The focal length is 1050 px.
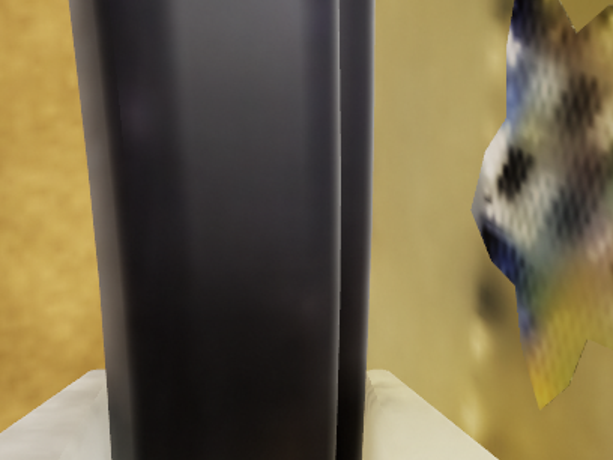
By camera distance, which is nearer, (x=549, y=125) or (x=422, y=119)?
(x=549, y=125)

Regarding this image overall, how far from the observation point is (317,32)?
0.395 feet

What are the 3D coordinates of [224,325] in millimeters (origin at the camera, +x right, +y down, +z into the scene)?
(-10, 12, 130)

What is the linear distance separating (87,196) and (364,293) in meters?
0.157

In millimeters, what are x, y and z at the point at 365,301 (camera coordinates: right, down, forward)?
(8, 10, 151)

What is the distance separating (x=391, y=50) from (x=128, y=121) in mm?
118

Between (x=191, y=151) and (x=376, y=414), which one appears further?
(x=376, y=414)

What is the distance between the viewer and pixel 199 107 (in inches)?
4.61

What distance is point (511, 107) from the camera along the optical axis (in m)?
0.189

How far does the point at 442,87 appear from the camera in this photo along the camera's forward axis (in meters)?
0.210

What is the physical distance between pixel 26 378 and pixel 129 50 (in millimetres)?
209

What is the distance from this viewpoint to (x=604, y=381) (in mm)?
180

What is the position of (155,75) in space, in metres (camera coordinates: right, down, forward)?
(-0.017, -0.017, 0.114)

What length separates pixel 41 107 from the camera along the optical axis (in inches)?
10.82

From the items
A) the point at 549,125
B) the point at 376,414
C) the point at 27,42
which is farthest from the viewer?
the point at 27,42

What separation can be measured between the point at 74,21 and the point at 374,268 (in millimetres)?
139

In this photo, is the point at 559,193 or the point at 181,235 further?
the point at 559,193

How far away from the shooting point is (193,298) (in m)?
0.127

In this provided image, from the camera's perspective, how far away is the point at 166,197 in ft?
0.396

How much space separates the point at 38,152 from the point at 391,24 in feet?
0.354

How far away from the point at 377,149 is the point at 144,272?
122mm

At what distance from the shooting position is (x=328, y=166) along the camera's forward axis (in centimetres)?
12.9

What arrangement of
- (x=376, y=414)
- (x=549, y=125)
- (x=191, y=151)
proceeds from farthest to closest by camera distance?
(x=549, y=125) → (x=376, y=414) → (x=191, y=151)
